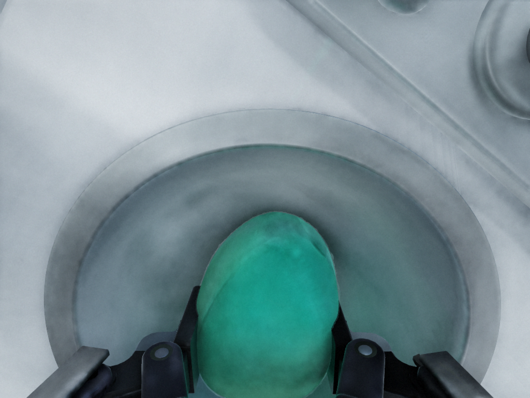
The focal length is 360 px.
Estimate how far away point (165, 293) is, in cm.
18.0
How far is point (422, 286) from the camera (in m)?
0.154
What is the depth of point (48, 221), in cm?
12.3
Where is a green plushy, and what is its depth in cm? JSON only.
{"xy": [264, 330], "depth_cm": 11.6}
